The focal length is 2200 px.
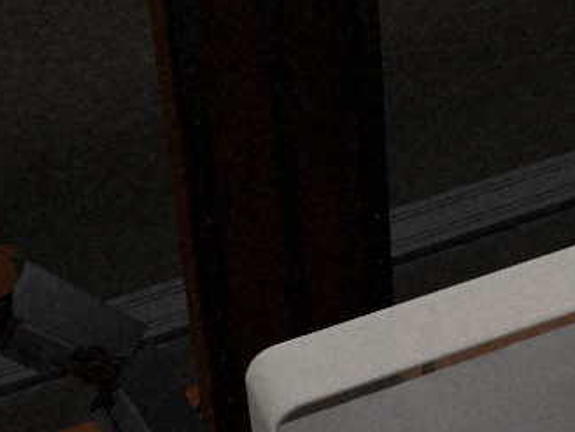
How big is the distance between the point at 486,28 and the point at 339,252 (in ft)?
3.868

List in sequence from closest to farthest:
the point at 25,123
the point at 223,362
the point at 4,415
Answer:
the point at 223,362 → the point at 4,415 → the point at 25,123

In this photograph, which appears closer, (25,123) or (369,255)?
(369,255)

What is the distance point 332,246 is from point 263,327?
0.077 meters

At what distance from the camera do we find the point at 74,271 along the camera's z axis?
237.2 cm

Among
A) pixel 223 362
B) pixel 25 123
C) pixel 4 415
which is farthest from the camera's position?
pixel 25 123

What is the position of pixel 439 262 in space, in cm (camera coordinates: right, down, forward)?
(16.2, 5.0, 234.2)

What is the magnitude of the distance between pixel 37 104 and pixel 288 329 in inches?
43.66

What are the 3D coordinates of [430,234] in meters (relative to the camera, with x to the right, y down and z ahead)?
(0.153, 0.020, 2.347)

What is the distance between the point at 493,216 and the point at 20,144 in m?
0.572

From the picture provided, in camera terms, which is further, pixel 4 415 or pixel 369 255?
pixel 4 415

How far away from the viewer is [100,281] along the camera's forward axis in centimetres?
235.5

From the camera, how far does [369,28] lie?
140.4cm

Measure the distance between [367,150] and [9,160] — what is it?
114.0cm

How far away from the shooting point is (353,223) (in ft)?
4.997

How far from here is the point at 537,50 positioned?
2643 millimetres

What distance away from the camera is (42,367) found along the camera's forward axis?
1.096 meters

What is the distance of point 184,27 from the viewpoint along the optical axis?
134.7 centimetres

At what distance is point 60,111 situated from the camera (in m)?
2.608

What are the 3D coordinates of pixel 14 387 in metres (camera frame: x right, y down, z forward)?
(-0.273, 0.171, 2.212)

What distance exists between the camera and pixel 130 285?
2.347 meters

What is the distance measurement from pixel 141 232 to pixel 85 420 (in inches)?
11.70
